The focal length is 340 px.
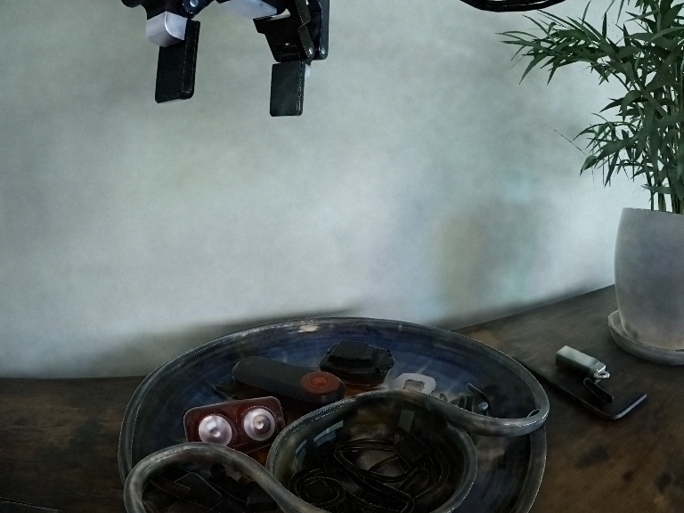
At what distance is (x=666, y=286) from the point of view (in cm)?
24.2

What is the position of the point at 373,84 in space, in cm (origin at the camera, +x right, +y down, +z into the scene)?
(3.4, -18.7, 33.5)

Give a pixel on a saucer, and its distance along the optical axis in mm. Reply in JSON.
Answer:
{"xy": [648, 354], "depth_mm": 255}

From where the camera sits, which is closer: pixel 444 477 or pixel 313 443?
pixel 444 477

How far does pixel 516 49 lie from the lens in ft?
1.29

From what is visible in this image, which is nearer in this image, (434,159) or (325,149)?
(325,149)

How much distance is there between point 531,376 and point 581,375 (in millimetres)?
120

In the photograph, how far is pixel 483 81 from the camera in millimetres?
381

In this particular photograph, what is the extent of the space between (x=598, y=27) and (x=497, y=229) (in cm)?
58.5

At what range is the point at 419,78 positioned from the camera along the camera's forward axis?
0.35 metres

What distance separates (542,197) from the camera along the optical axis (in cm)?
44.3

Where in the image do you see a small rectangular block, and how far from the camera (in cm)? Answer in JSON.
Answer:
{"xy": [588, 365], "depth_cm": 25.1}

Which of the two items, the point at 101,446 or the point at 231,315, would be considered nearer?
the point at 101,446

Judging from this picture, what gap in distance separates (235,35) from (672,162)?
49.1 centimetres

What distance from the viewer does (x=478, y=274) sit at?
1.371 ft

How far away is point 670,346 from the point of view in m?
0.25

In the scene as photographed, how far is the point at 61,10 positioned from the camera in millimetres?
205

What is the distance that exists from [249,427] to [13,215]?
31.9 cm

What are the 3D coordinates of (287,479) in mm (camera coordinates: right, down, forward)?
(-29, 118, 152)

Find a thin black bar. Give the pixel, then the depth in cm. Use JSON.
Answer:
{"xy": [611, 417], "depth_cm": 18.8}
